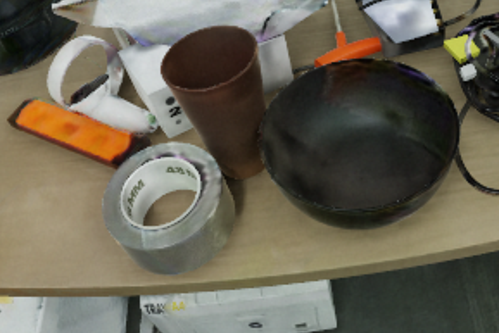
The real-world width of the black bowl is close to 167 millimetres.
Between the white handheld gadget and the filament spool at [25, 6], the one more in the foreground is the white handheld gadget.
